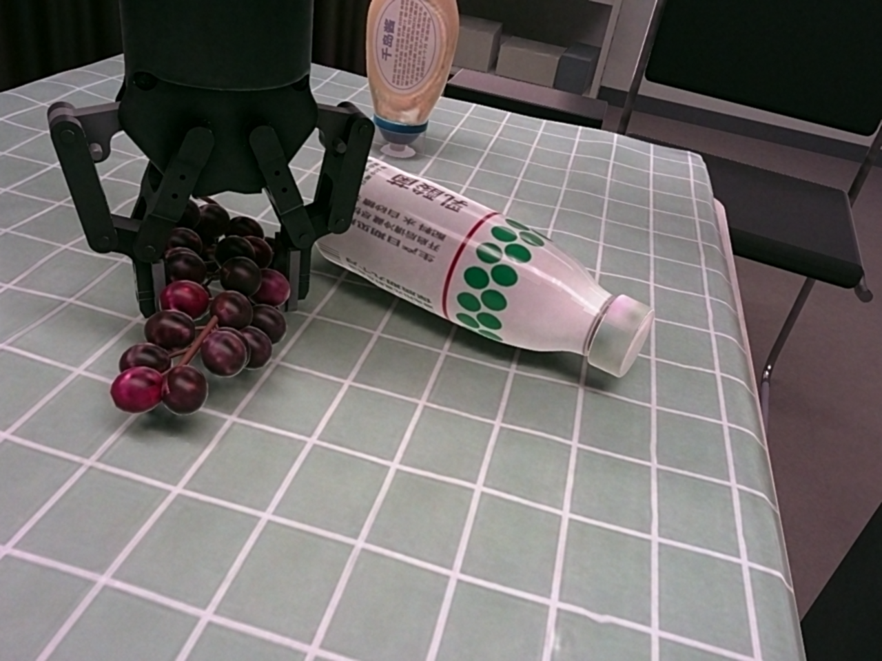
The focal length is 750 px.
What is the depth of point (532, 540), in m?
0.31
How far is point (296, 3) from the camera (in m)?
0.29
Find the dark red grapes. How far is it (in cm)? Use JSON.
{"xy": [257, 313], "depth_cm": 35.4}
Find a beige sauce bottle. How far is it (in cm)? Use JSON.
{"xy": [404, 56], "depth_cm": 59.5}
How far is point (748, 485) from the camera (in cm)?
35.6
